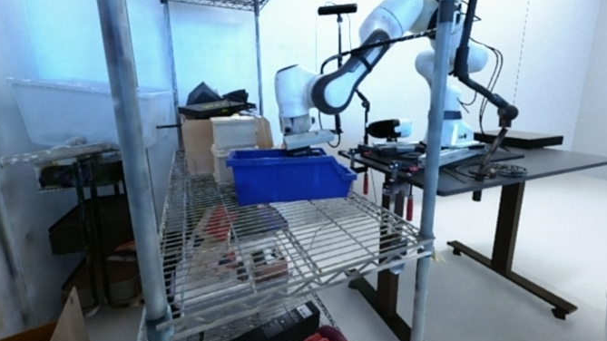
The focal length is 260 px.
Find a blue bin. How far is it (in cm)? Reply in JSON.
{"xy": [300, 179], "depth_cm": 73.3}
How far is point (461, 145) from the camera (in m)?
1.019
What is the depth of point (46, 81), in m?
1.167
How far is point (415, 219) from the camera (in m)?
2.157
